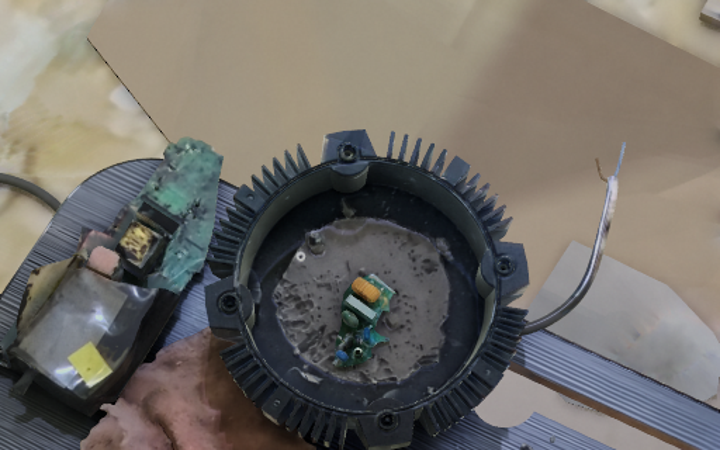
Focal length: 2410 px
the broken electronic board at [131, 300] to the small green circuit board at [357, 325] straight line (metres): 0.13
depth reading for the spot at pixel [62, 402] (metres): 1.40
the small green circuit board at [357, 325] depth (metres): 1.38
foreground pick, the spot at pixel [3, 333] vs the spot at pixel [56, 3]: spot at pixel [3, 333]
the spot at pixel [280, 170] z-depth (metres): 1.37
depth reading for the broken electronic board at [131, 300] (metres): 1.39
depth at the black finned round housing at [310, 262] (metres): 1.39
